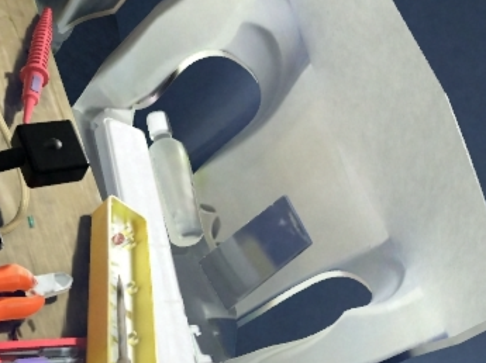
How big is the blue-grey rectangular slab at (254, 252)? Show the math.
Actual size ≈ 14.1 cm
Opposite edges: (212, 286), (299, 218)
Size in the image = √((299 - 212)² + (286 - 218)²) = 110 px
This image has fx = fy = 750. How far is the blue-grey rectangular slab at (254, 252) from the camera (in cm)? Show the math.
Depth = focal length · actual size / size in the image = 750 · 14.1 / 110 = 96.1 cm
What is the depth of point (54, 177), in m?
0.512
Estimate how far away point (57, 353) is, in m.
0.650
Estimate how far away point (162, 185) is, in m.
0.946
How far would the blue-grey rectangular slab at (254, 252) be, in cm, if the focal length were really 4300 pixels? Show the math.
Depth = focal length · actual size / size in the image = 4300 · 14.1 / 110 = 551.2 cm
